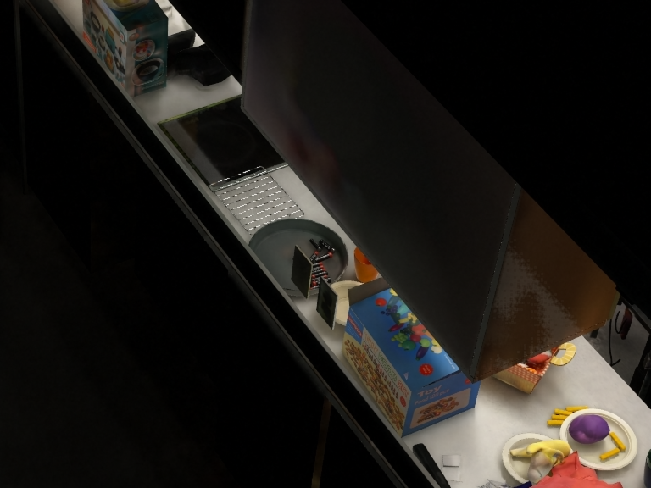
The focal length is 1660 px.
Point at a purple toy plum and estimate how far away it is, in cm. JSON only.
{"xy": [587, 430], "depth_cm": 378.6}
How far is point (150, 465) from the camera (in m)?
4.776
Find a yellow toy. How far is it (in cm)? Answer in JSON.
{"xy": [541, 465], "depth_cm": 372.0}
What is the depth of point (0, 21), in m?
5.177
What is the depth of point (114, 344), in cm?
508.4
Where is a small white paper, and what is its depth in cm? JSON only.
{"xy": [448, 460], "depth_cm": 375.8}
